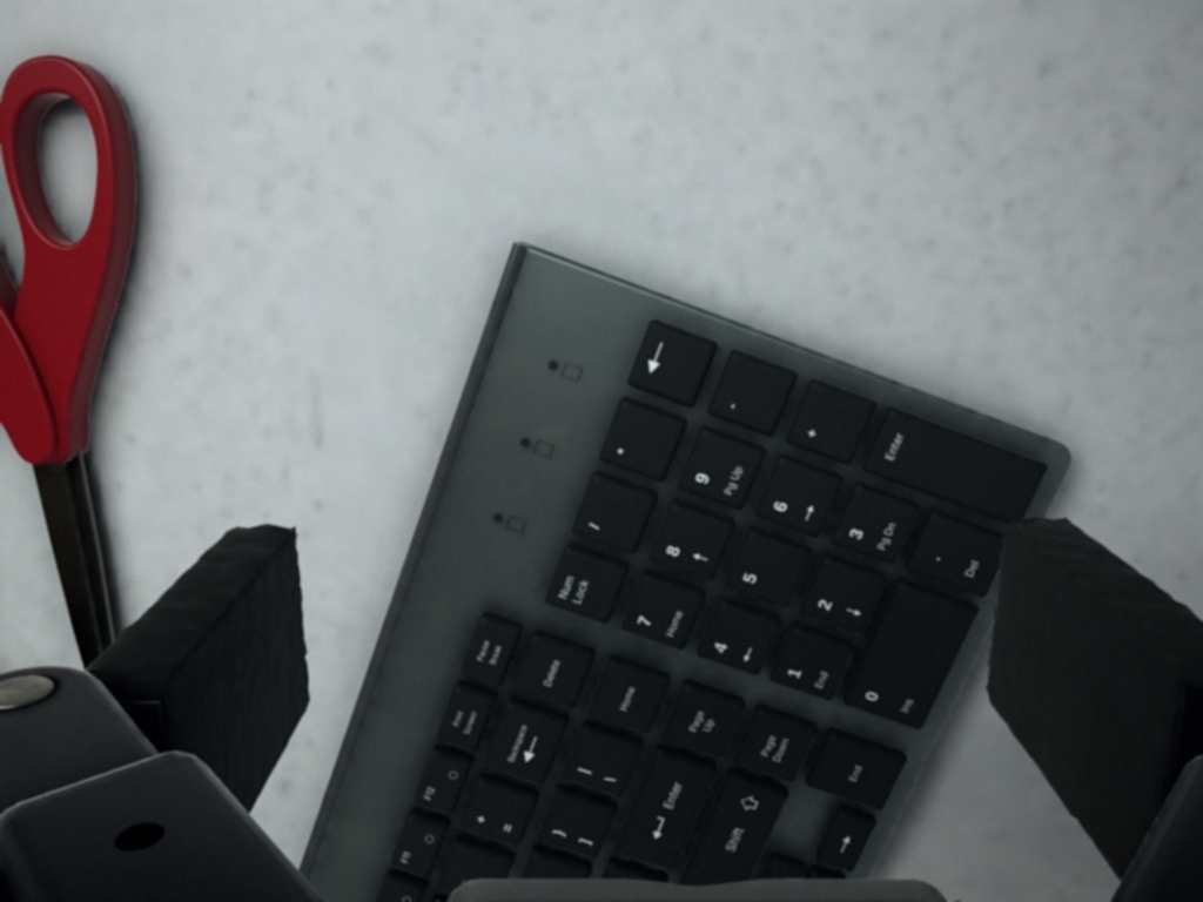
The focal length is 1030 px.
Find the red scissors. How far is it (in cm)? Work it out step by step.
Location: (56, 303)
Edges: (68, 58), (68, 609)
Apparent size = 609 - 58 = 551 px
Physical size: about 13.6 cm
Distance = focal length * physical size / apparent size = 1030 * 13.6 / 551 = 25.4 cm
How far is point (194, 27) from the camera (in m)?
0.245
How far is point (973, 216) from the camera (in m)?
0.238
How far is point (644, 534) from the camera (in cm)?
24.4
